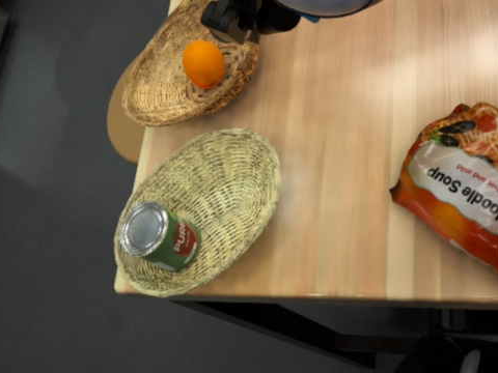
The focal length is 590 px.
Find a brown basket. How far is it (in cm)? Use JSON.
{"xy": [236, 81], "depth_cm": 72.1}
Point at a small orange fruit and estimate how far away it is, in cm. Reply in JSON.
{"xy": [203, 62], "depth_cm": 77.0}
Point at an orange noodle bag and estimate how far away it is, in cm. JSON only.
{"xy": [486, 175], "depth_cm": 55.1}
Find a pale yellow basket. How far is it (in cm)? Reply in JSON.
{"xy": [274, 183], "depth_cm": 67.6}
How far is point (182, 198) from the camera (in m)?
0.751
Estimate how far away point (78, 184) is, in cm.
234.2
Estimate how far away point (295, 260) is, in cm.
66.2
